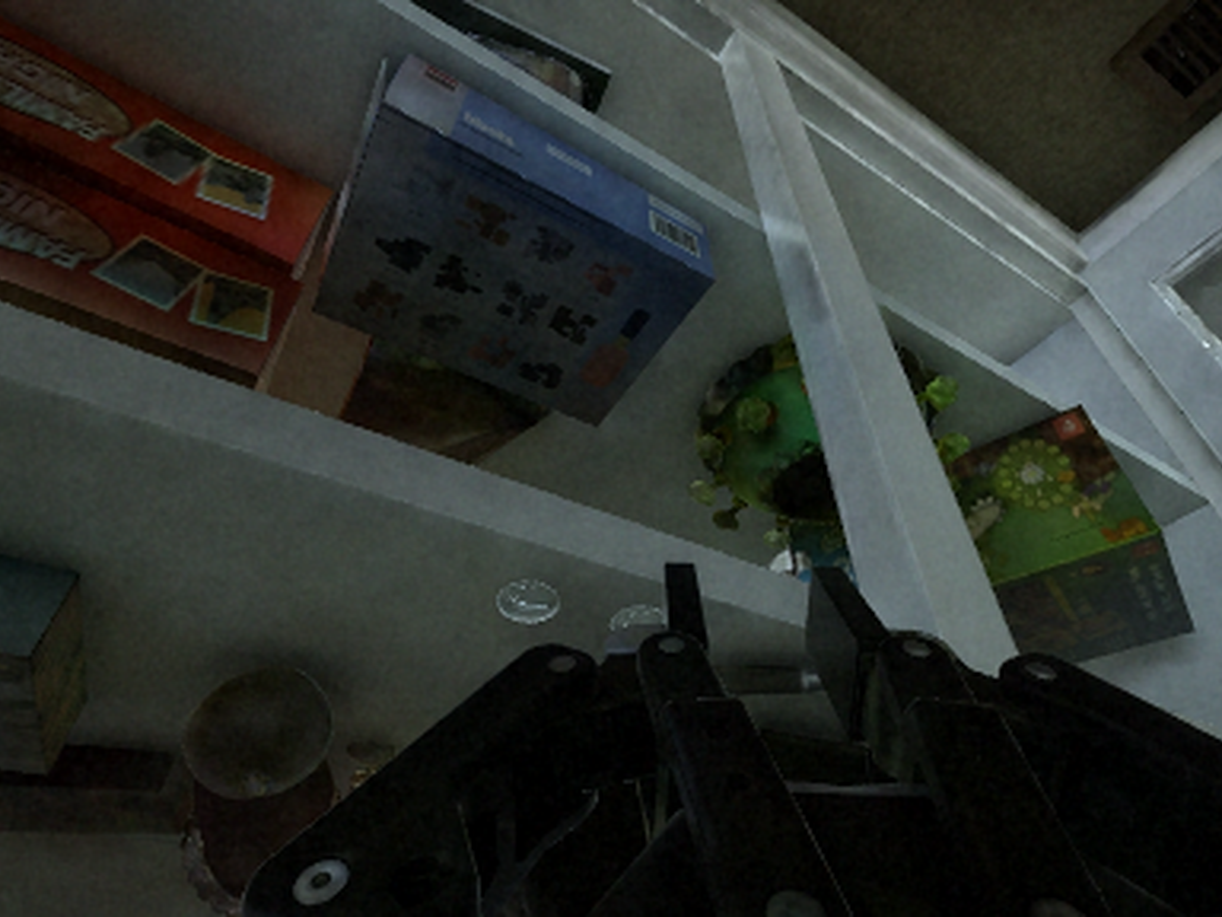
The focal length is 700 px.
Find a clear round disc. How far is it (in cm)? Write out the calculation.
Location: (533, 600)
Opposite edges: (497, 603), (560, 603)
Span in the image = 560 − 497 = 63 px
Actual span ≈ 1.9 cm
Distance = focal length × actual span ÷ span in the image = 700 × 1.9 ÷ 63 = 21.1 cm
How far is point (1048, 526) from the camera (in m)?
0.532
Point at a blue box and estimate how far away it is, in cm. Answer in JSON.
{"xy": [561, 310], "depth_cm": 41.2}
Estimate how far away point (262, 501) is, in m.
0.184
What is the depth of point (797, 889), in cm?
6.8
